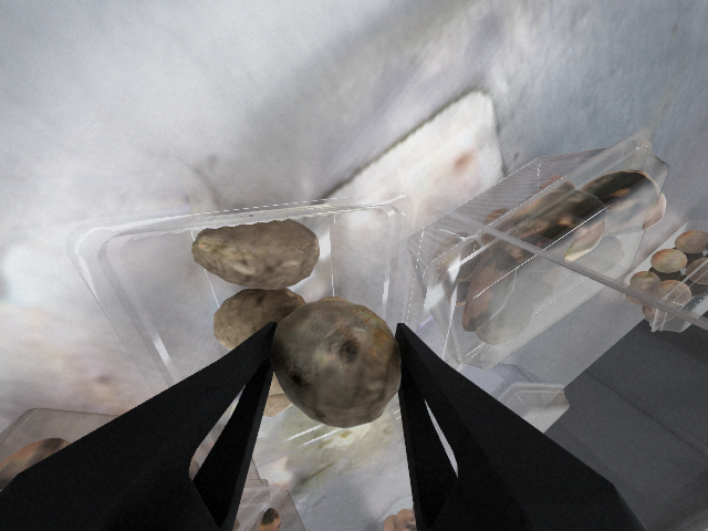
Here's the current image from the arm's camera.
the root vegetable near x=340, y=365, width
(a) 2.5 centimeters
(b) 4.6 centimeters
b
